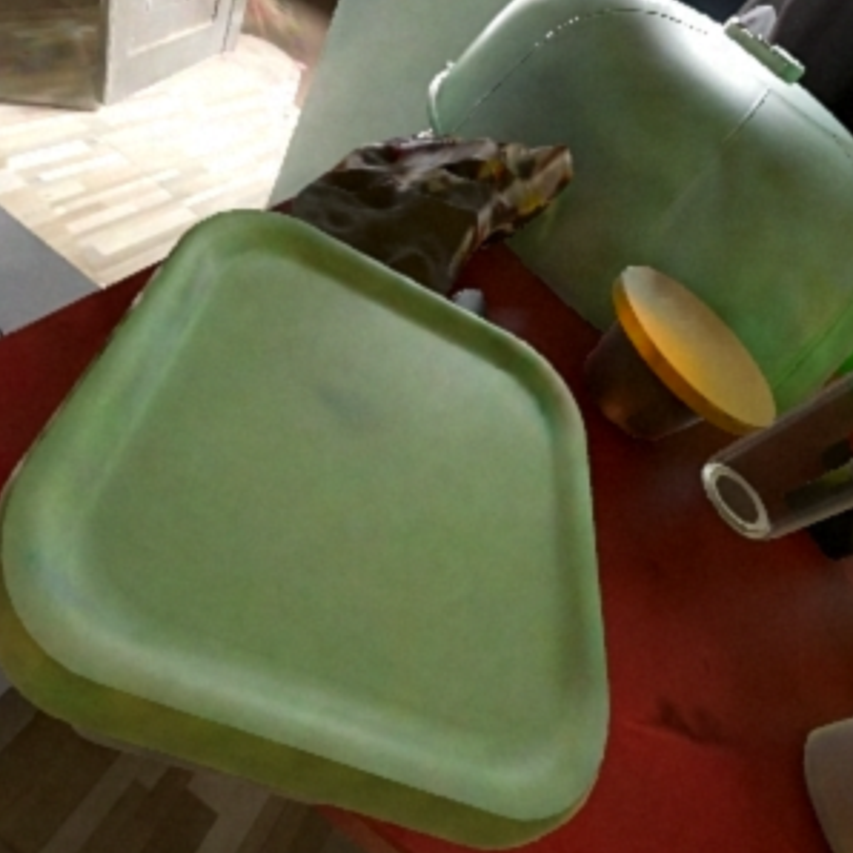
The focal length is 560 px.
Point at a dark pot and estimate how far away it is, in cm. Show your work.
Location: (636, 393)
Edge pixels: (595, 349), (668, 435)
Apparent size = √((668 − 595)² + (435 − 349)²) = 113 px
Physical size ≈ 7.7 cm
Depth = focal length × physical size ÷ apparent size = 560 × 7.7 ÷ 113 = 38.2 cm
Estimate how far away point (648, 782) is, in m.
0.25
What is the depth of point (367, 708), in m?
0.11
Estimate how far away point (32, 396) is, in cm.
22.7
